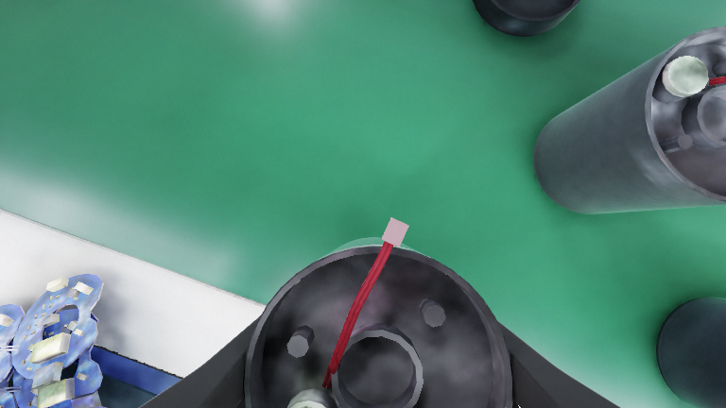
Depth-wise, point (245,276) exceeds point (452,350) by 107 mm.
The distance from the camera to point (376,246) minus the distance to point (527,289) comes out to -111 mm.
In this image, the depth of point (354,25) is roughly 202 mm.
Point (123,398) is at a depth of 184 mm.
